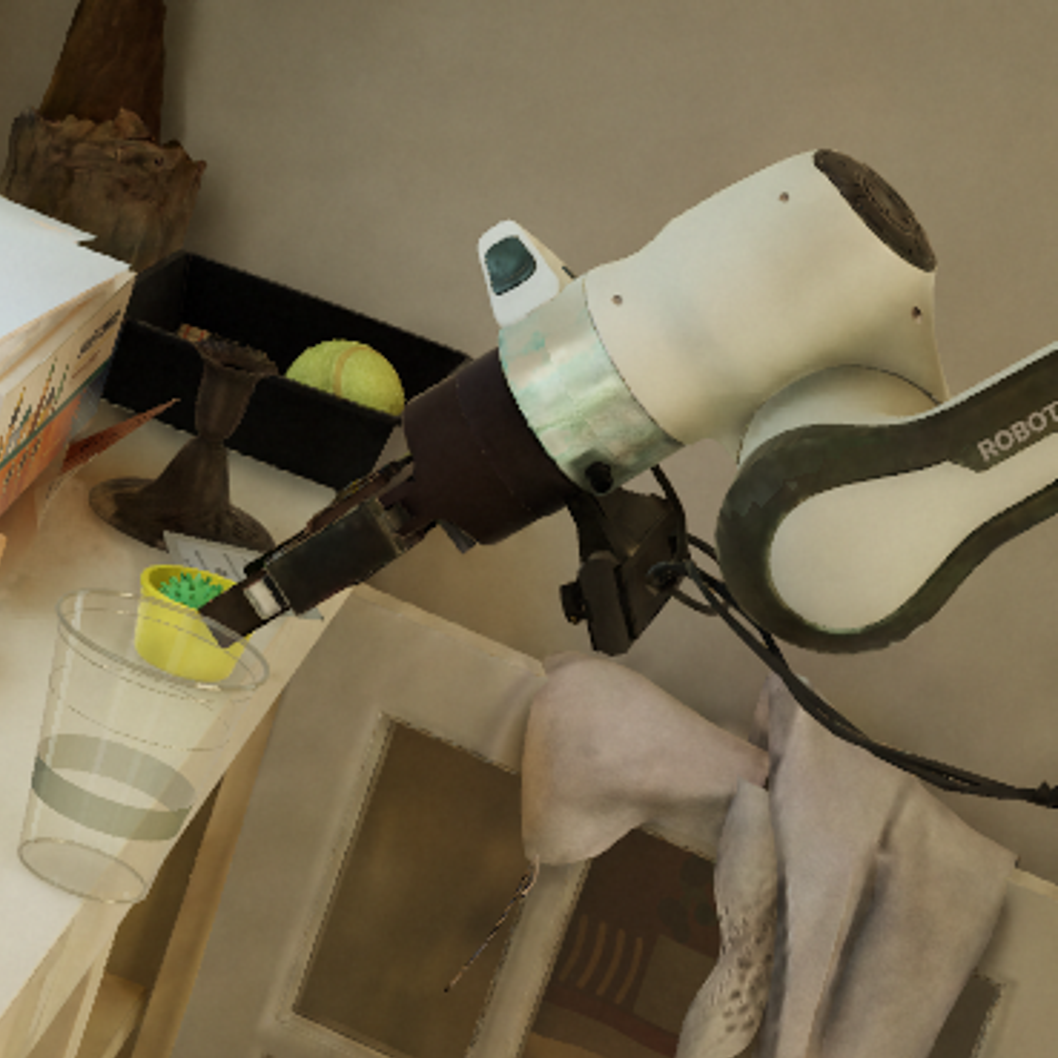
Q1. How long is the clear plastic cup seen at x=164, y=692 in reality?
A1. 0.13 m

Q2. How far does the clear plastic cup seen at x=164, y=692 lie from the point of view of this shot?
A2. 2.27 m

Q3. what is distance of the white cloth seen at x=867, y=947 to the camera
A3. 3.04 m

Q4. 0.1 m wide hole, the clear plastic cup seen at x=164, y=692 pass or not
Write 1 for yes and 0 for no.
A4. 1

